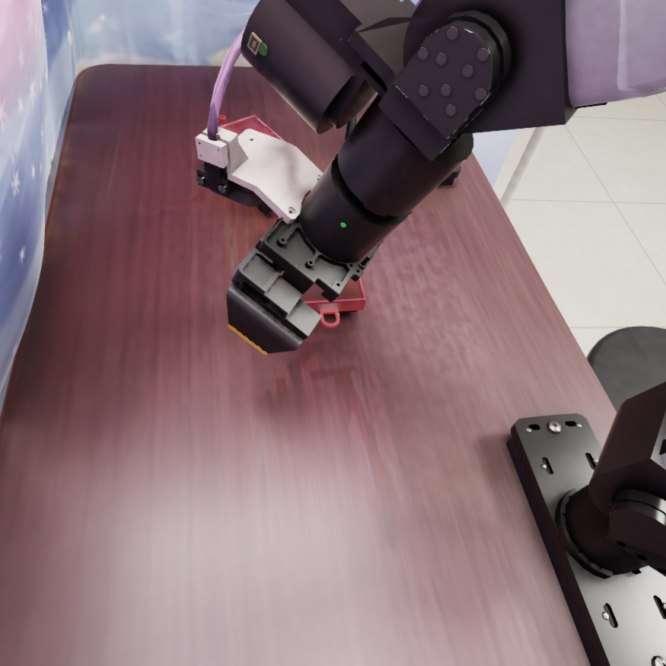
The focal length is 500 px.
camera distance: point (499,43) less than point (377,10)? yes
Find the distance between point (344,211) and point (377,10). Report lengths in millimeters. 100
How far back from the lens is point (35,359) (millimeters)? 458
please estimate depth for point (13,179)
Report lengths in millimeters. 329
